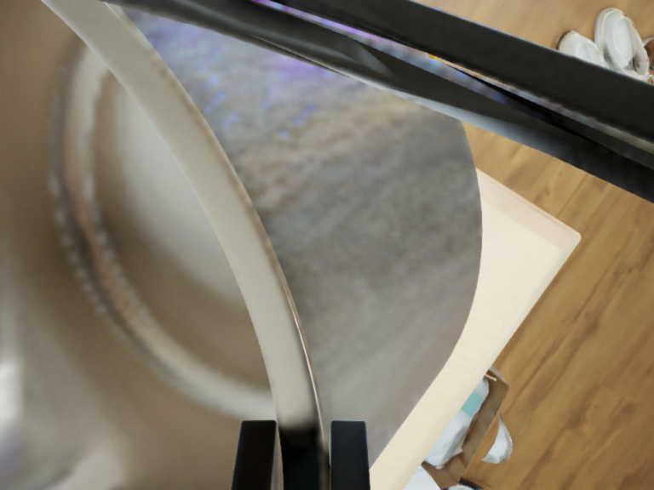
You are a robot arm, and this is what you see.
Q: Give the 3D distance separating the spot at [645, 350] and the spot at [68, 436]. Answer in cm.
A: It comes to 187.8cm.
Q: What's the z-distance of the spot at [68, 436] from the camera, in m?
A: 0.319m, roughly.
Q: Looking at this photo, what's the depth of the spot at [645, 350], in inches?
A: I'd say 75.7in.
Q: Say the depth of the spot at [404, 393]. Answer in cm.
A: The camera is 21.3cm from the spot at [404, 393].
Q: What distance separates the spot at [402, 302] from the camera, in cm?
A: Close to 19.6cm.
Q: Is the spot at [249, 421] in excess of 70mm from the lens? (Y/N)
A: Y
